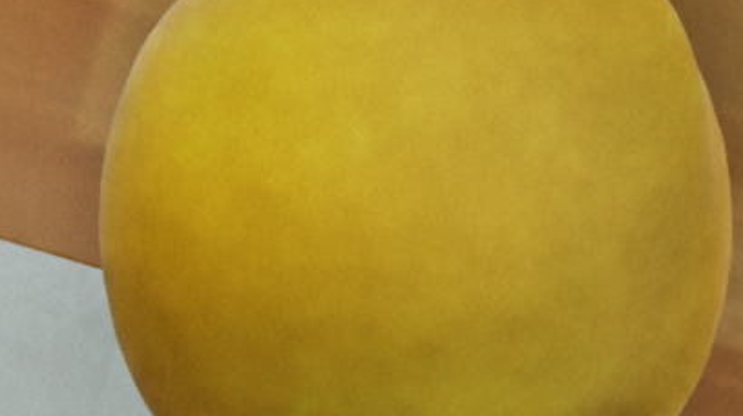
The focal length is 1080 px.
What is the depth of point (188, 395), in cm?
9.2
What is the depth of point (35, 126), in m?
0.14
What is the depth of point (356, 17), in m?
0.08
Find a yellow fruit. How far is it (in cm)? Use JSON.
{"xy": [442, 75], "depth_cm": 7.9}
